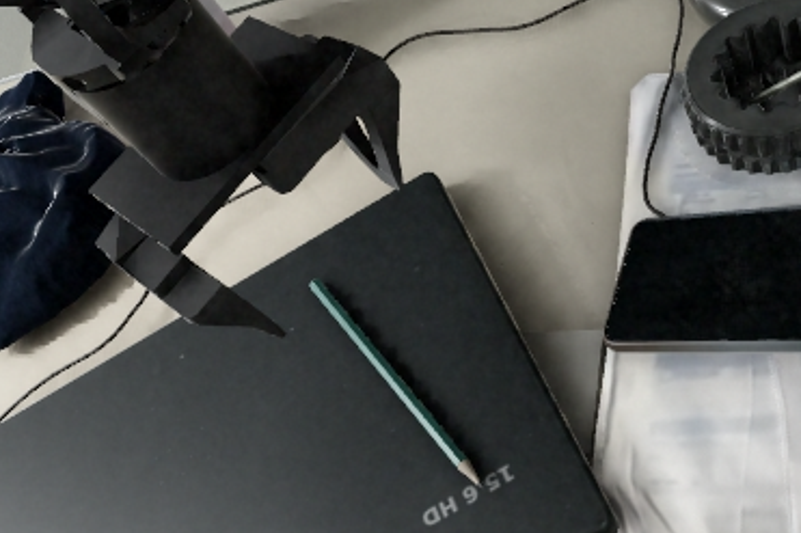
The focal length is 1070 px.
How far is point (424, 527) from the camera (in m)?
0.53
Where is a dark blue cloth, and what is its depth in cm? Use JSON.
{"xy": [1, 169], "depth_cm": 72.5}
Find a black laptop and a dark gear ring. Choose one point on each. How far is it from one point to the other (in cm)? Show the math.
Black laptop: at (251, 486), depth ≈ 57.3 cm
Dark gear ring: at (737, 55), depth ≈ 59.3 cm
Difference across the image ≈ 35.4 cm
Depth difference = 59.3 − 57.3 = 2.0 cm
Distance = √(difference across the image² + depth difference²) = √(35.4² + 2.0²) = 35.5 cm
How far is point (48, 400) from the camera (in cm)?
65.4
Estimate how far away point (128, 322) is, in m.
0.69
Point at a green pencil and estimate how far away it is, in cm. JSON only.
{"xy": [445, 447], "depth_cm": 53.6}
